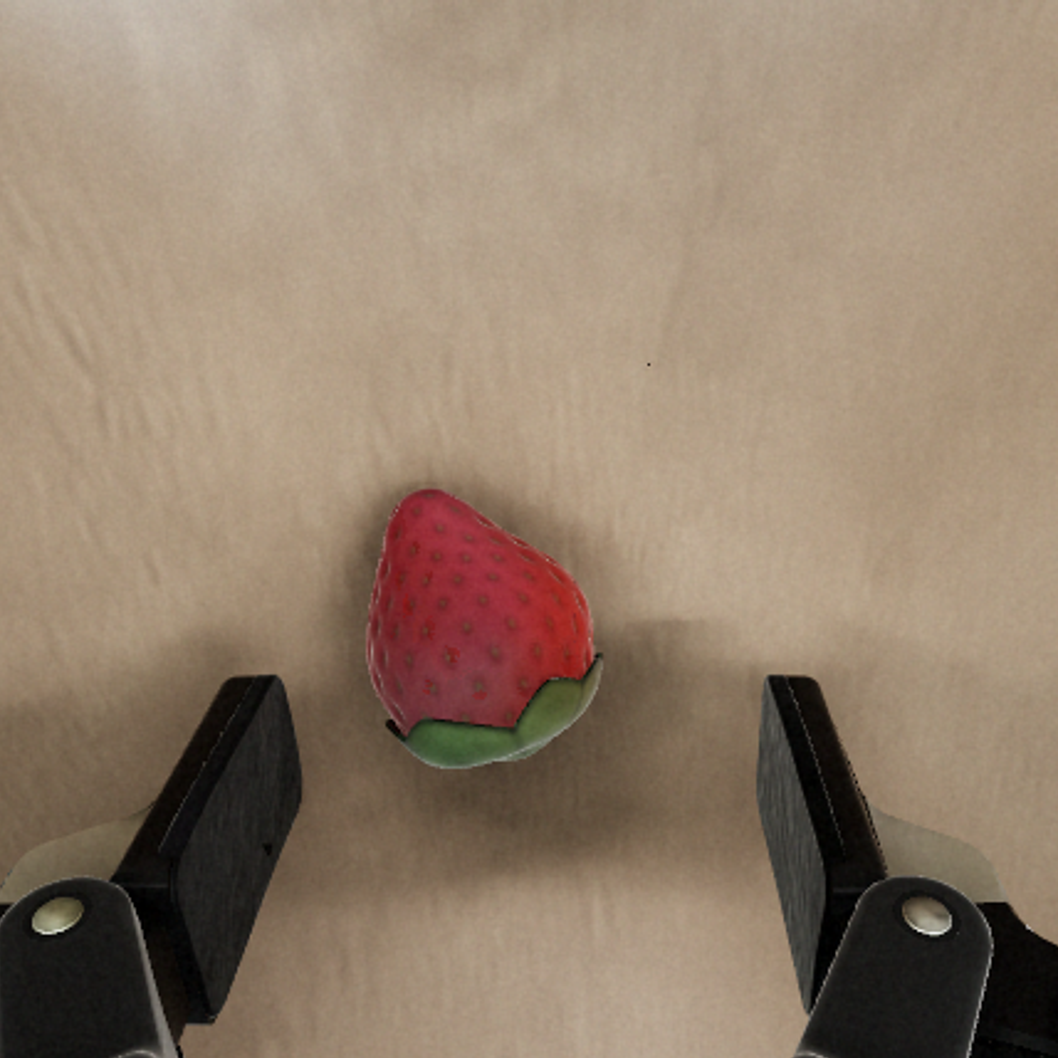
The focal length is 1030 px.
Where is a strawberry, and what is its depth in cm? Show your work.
Pixel: (441, 653)
Edges: (373, 585), (578, 718)
Size in pixels = sqrt((578 - 373)^2 + (718 - 585)^2) = 244 px
Actual size ≈ 3.3 cm
Depth = focal length * actual size / size in pixels = 1030 * 3.3 / 244 = 13.9 cm
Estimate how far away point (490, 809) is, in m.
0.172
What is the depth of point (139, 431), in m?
0.135
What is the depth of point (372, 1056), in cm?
17.5
